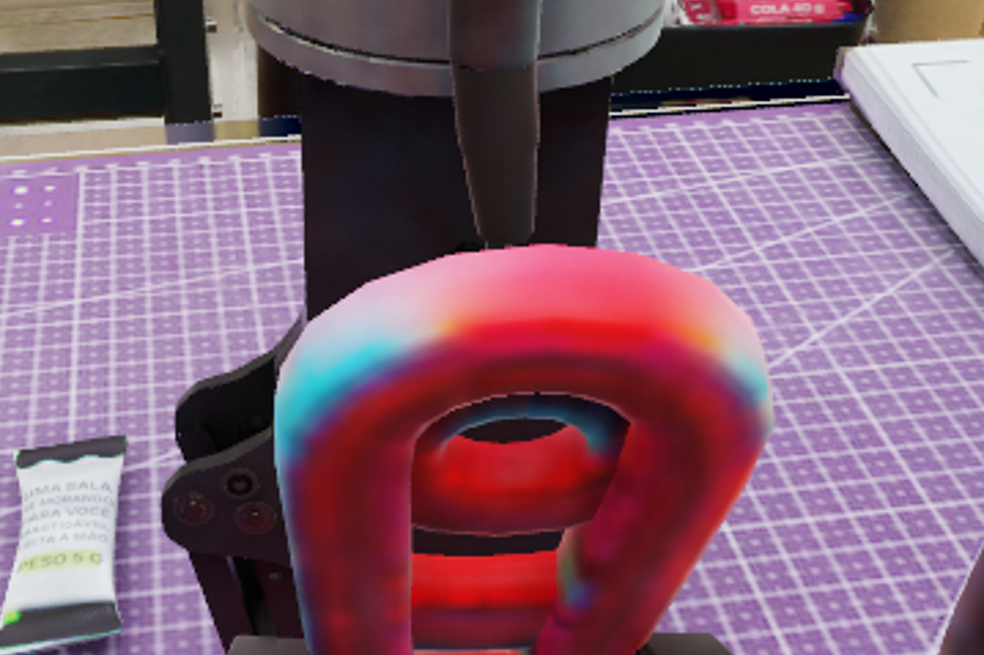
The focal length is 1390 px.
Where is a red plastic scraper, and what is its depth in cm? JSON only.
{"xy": [343, 431], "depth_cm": 9.9}
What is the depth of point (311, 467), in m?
0.10
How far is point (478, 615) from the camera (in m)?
0.13
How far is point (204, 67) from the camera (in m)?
1.06
